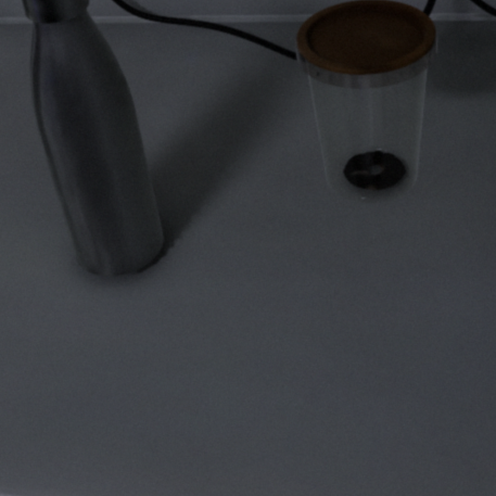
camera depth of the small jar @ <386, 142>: 0.751m
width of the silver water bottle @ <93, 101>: 0.069m
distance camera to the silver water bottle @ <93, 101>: 0.676m
